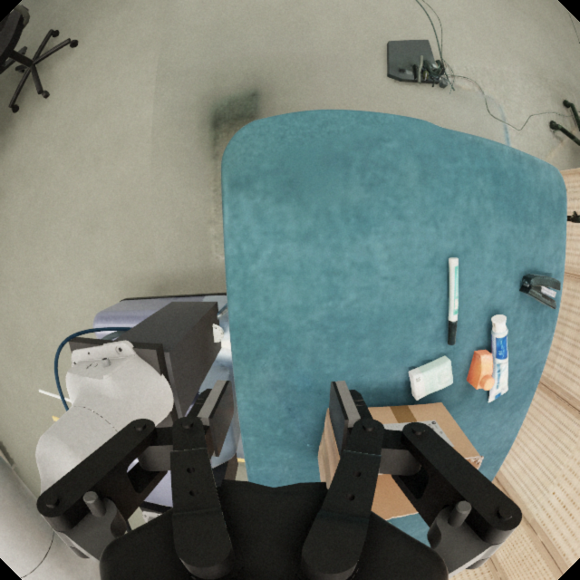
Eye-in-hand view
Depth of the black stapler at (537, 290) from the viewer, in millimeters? Around 362 millimetres.
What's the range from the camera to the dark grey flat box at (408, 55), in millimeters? Its depth is about 853 millimetres.
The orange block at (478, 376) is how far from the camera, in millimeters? Depth: 388 millimetres.
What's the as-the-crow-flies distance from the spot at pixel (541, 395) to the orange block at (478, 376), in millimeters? I get 1008 millimetres.
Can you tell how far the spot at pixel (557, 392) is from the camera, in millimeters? Maybe 719 millimetres.
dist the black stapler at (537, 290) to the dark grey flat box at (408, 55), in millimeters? Close to 1207 millimetres.
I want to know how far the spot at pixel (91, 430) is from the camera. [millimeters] I'd say 232 millimetres.
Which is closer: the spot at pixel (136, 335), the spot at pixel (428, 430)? The nearer one is the spot at pixel (428, 430).
